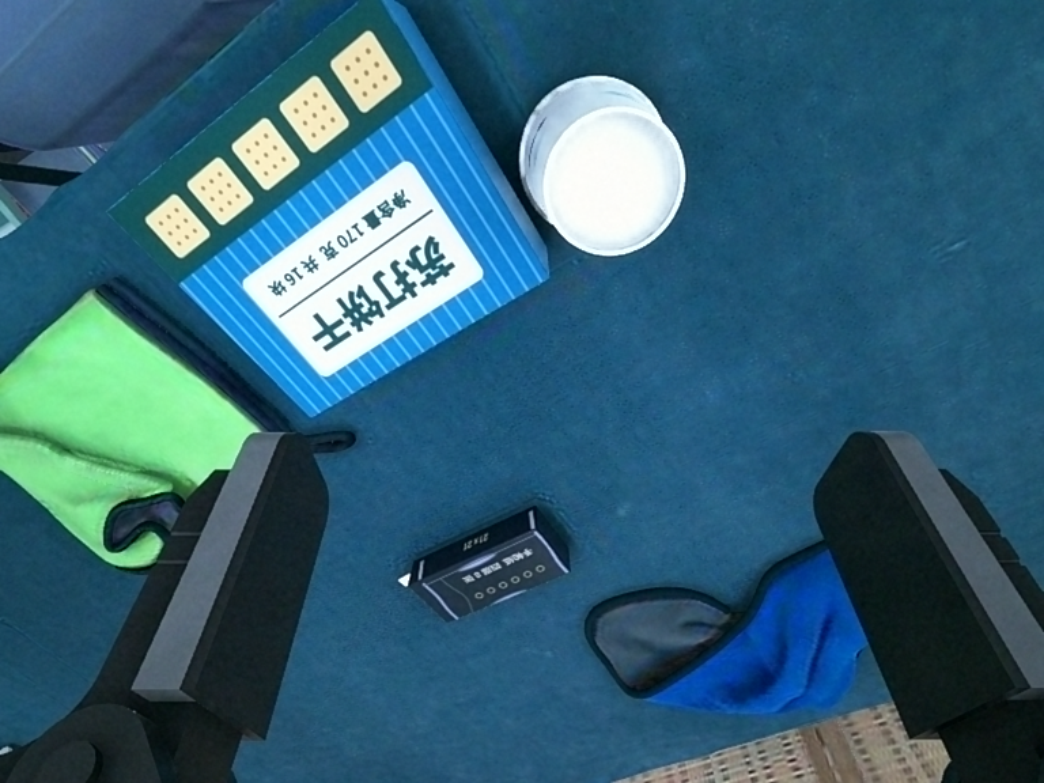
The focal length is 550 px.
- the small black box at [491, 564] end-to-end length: 12 cm
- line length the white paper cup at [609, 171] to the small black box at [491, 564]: 29 cm
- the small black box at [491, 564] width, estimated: 6 cm
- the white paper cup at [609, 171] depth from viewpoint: 21 cm
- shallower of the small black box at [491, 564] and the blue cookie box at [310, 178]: the blue cookie box
